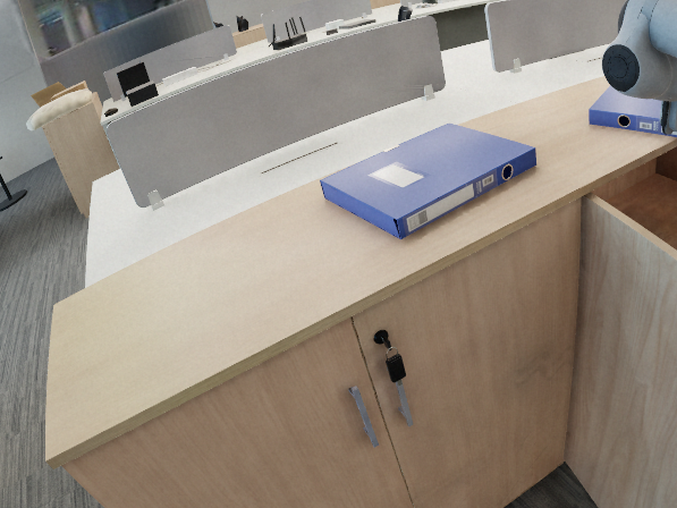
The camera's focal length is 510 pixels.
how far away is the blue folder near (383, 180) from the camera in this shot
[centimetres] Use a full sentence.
The blue folder near (383, 180) has a depth from the camera of 84.6 cm.
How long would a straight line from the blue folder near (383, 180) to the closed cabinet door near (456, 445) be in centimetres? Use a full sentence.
In the real scene, the blue folder near (383, 180) and the closed cabinet door near (456, 445) are separated by 51.8 cm, point to point.
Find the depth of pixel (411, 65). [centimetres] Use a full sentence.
The z-distance from the camera to pixel (411, 65) is 173.5 cm.
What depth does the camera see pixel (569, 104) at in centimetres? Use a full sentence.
From the look of it, pixel (569, 104) is 108.5 cm from the camera.
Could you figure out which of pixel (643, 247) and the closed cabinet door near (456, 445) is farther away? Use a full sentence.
For pixel (643, 247) versus the closed cabinet door near (456, 445), the deeper object is the closed cabinet door near (456, 445).
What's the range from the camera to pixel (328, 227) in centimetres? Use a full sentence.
The camera sees pixel (328, 227) at a depth of 83.7 cm.
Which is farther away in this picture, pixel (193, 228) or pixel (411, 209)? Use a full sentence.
Between pixel (193, 228) and pixel (411, 209), the one lying at greater depth is pixel (193, 228).
